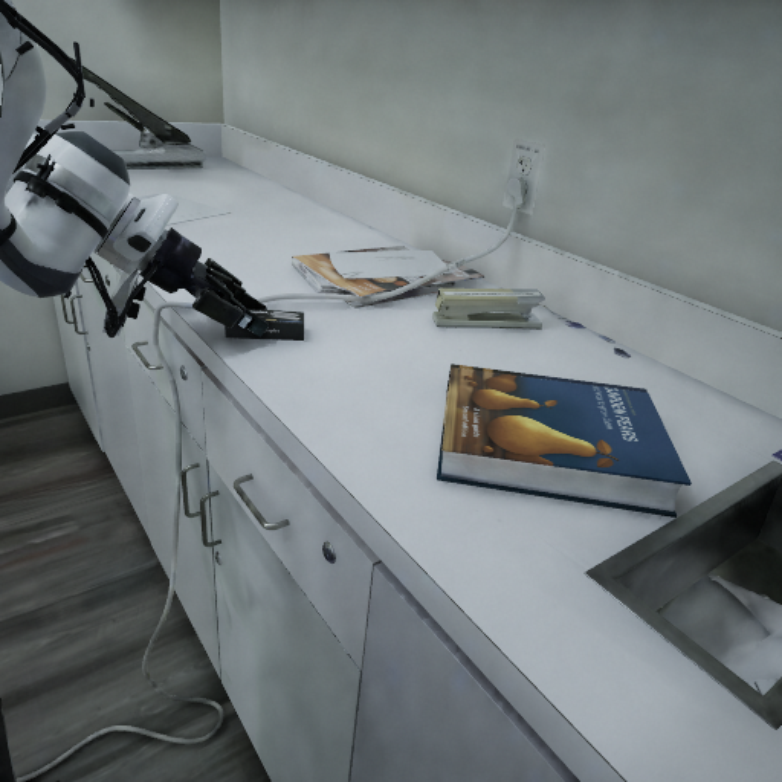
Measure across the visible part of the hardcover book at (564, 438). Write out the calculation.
Real size ≈ 24.1 cm
Opposite edges: (442, 419), (678, 456)
Size in the image = √((678 − 442)² + (456 − 419)²) = 239 px
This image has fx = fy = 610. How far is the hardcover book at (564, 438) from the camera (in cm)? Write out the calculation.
Depth = focal length × real size ÷ size in the image = 610 × 24.1 ÷ 239 = 61.5 cm
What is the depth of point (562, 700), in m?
0.421
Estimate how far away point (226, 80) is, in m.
1.984
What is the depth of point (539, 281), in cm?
109.0
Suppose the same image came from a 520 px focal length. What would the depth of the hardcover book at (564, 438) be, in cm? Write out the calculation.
Depth = focal length × real size ÷ size in the image = 520 × 24.1 ÷ 239 = 52.4 cm
